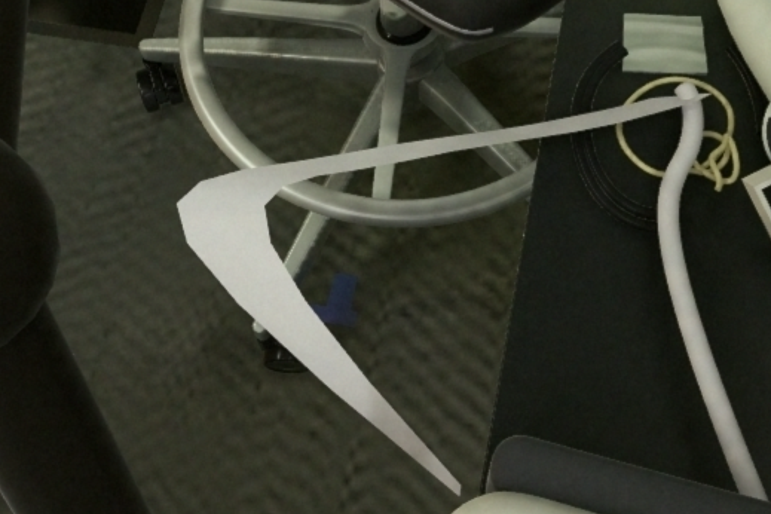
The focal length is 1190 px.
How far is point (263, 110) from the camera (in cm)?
156.3
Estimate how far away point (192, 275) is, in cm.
146.3
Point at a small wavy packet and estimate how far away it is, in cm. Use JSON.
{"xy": [684, 40], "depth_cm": 58.0}
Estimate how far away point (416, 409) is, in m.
1.35
